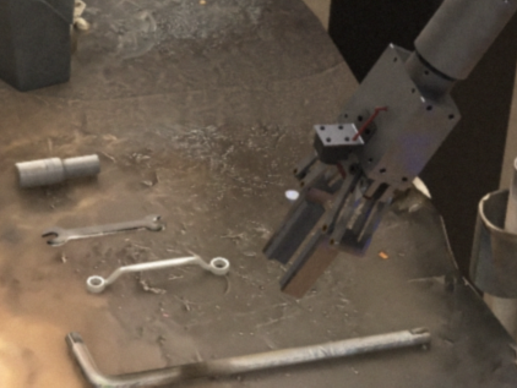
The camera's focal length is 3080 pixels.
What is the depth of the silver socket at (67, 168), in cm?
276.1
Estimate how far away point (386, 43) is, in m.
3.26
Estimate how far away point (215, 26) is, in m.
2.99
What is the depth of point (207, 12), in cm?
301.0
